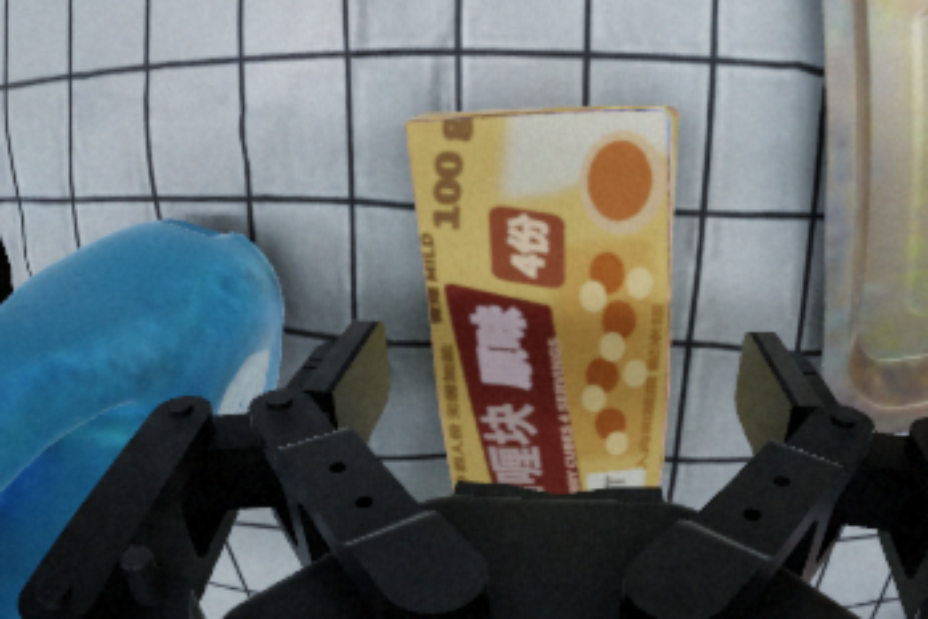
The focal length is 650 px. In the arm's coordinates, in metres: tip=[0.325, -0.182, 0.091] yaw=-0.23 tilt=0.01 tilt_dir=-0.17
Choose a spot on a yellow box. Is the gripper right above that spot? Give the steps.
Yellow box: at (517, 205)
Going straight down, the gripper lands at: (564, 308)
Error right in the picture ≈ -0.014 m
Error up in the picture ≈ 0.030 m
Picture right, in the arm's axes = (cos(yaw), sin(yaw)) = (cos(-0.23), sin(-0.23)) = (0.974, -0.228)
Picture up, in the arm's axes = (-sin(yaw), cos(yaw)) = (0.228, 0.974)
Move = error right × picture right + error up × picture up = -0.014 × (0.974, -0.228) + 0.030 × (0.228, 0.974) = (-0.007, 0.032) m
Goal = tip + move = (0.325, -0.182) + (-0.007, 0.032) = (0.318, -0.150) m
Length of the move = √((-0.007)² + 0.032²) = 0.033 m
Lined up (within 0.02 m)? 0.033 ≥ 0.02, so no
